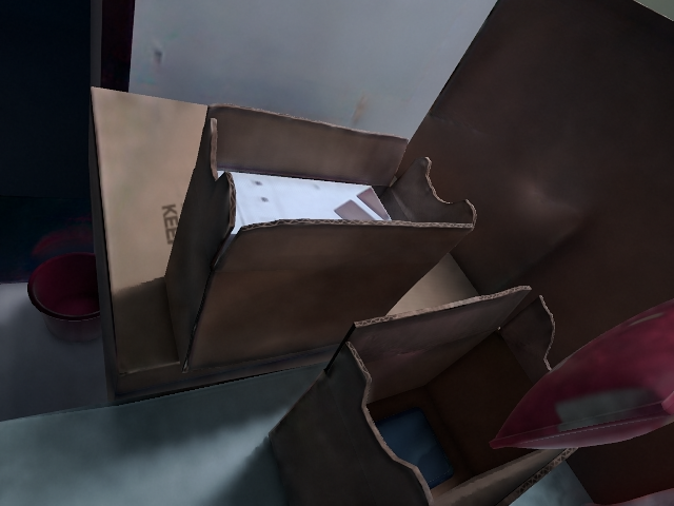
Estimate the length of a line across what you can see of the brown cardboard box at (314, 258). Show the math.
Physical size: about 23.0 cm
Endpoints: (176, 232), (421, 278)
Apparent size = sqrt((421 - 176)^2 + (278 - 232)^2) = 249 px
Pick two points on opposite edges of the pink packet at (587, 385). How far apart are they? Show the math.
Physical size: about 4.8 cm
Endpoints: (573, 353), (614, 442)
Apparent size = sqrt((614 - 573)^2 + (442 - 353)^2) = 98 px
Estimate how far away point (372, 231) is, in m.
0.281
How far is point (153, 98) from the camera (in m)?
0.602
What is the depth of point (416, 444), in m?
0.424
